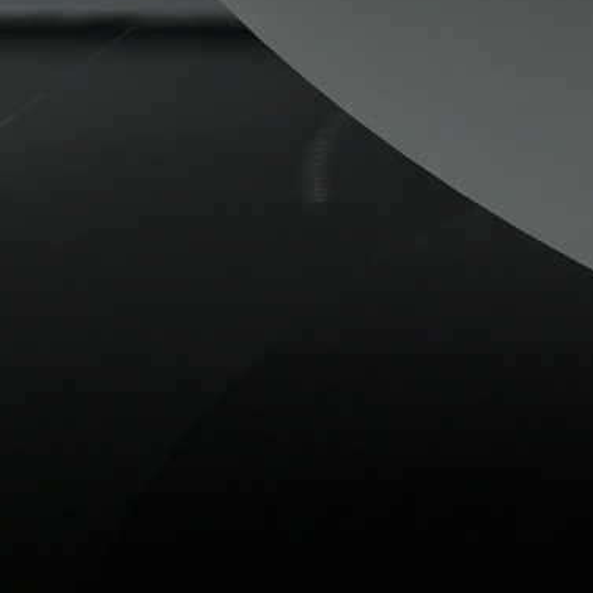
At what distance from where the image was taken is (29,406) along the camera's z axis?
14.4cm

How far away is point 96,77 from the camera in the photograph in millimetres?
333

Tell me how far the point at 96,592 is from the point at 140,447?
0.028 metres

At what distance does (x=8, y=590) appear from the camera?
10.9 centimetres

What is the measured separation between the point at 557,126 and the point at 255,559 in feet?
0.187

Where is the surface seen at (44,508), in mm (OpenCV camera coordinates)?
(-31, 26, 122)

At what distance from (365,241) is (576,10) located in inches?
4.47

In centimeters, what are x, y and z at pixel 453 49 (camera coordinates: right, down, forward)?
(1.6, -2.5, 10.5)

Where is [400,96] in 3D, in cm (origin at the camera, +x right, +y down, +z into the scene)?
(1.2, -2.4, 12.5)

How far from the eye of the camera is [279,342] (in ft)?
0.533

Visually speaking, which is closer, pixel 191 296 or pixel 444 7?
pixel 444 7

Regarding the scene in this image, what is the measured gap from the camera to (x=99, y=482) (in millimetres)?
127

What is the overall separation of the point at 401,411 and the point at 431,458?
0.012 meters

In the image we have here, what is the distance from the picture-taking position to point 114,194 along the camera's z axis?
0.227 m

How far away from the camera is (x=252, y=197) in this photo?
0.225 metres

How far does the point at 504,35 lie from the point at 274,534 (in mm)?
60

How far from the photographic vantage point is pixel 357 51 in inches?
4.75

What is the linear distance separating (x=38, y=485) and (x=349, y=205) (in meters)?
0.113

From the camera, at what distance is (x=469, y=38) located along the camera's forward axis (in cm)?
10.2
